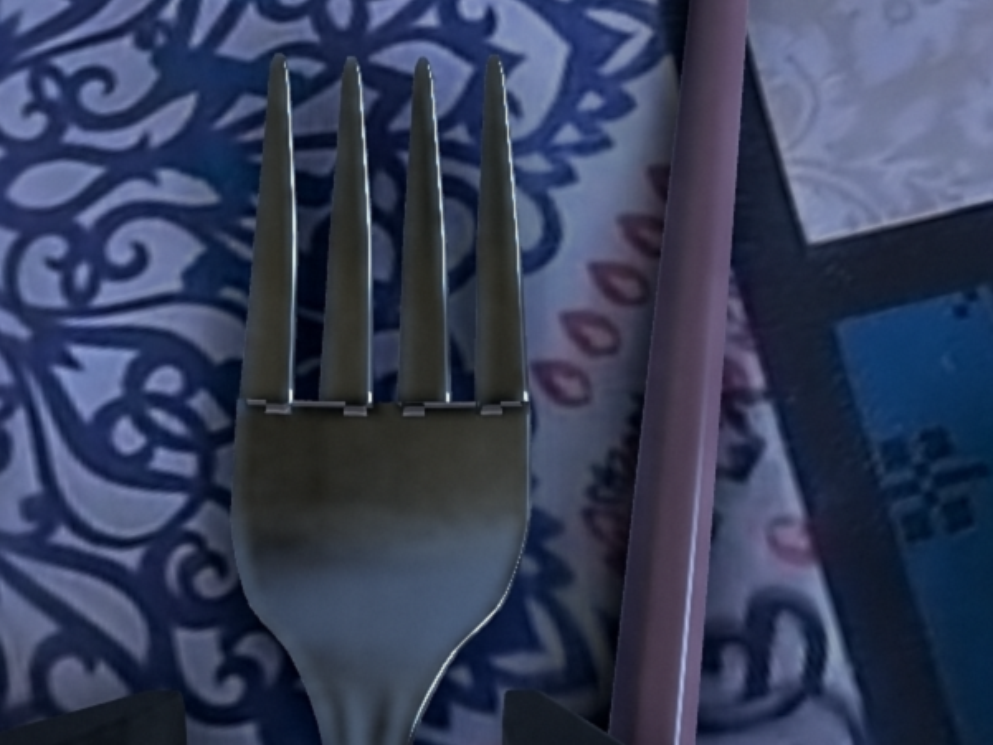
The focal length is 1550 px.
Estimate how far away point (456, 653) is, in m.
0.126
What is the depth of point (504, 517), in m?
0.131
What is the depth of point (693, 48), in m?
0.140
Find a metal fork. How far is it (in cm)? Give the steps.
Pixel: (407, 512)
Edges: (234, 438), (530, 440)
Size in the image = sqrt((530 - 234)^2 + (440 - 438)^2) = 296 px
Physical size: about 2.5 cm
Distance = focal length * physical size / size in the image = 1550 * 2.5 / 296 = 13.1 cm
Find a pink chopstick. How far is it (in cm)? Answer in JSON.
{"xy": [648, 607], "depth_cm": 12.6}
